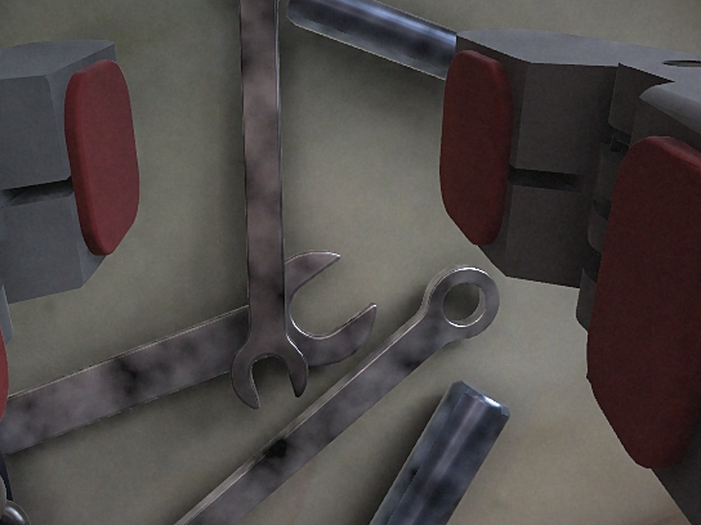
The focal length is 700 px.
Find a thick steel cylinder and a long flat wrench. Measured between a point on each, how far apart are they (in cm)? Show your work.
Thick steel cylinder: at (445, 438), depth ~ 18.2 cm
Long flat wrench: at (35, 403), depth ~ 19.2 cm
Offset across the image ~ 11.1 cm
Depth offset = 19.2 - 18.2 = 1.0 cm
Straight-line distance = sqrt(offset across the image**2 + depth offset**2) = sqrt(11.1**2 + 1.0**2) = 11.1 cm
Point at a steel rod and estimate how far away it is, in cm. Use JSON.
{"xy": [315, 12], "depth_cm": 17.0}
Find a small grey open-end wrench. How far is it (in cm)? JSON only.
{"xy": [267, 76], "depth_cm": 18.1}
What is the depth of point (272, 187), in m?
0.182
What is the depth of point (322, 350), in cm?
19.1
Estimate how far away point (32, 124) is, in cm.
10.2
